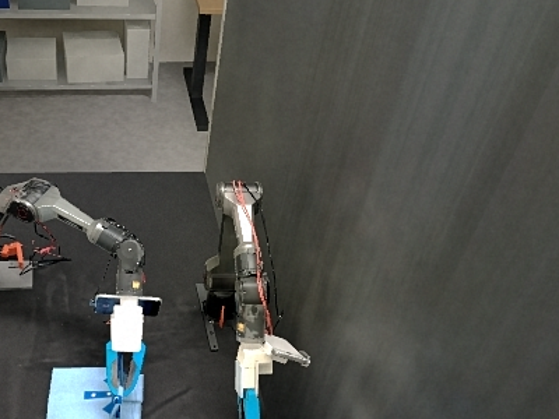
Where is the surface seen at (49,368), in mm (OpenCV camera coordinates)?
(-555, 384, 1533)

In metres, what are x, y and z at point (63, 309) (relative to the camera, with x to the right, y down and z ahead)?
(-0.567, 0.263, 1.676)

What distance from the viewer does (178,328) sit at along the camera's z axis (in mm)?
1702

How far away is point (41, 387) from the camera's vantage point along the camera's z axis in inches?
58.59

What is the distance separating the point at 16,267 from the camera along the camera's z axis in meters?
1.747

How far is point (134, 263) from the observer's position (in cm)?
143.2

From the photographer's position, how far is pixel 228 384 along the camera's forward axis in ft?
5.256

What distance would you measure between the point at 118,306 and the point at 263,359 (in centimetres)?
34.7

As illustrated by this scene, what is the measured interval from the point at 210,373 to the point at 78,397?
326 millimetres

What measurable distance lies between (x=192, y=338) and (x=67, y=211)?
482 millimetres

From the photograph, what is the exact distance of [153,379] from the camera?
1570 mm

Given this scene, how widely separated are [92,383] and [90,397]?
3.9cm

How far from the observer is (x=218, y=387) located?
159.0 centimetres

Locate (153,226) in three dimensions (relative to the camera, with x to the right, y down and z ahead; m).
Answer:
(-0.385, 0.053, 1.979)

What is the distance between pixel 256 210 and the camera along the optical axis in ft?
4.796

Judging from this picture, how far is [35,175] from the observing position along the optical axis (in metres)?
2.064
